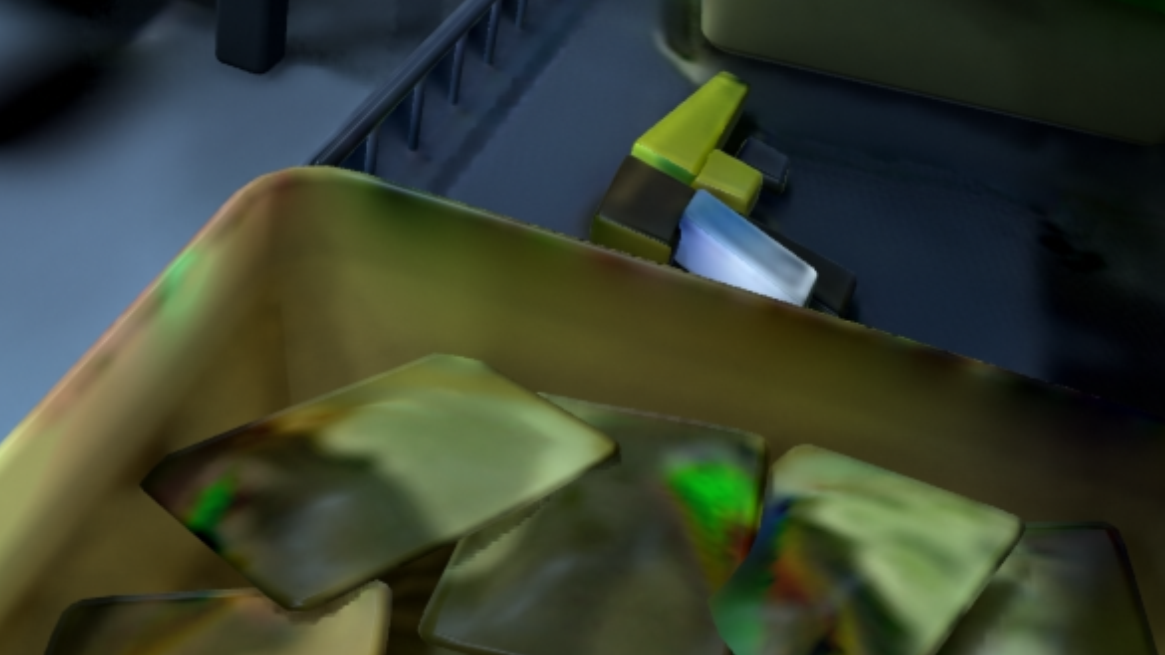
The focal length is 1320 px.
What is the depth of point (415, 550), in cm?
20.5
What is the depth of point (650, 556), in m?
0.21
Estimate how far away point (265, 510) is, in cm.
20.5
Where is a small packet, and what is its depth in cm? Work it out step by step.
Pixel: (801, 634)
Edge pixels: (746, 557), (939, 647)
Size in the image = sqrt((939 - 746)^2 + (647 - 557)^2) = 213 px
Physical size: about 3.5 cm
Depth = focal length * physical size / size in the image = 1320 * 3.5 / 213 = 21.7 cm
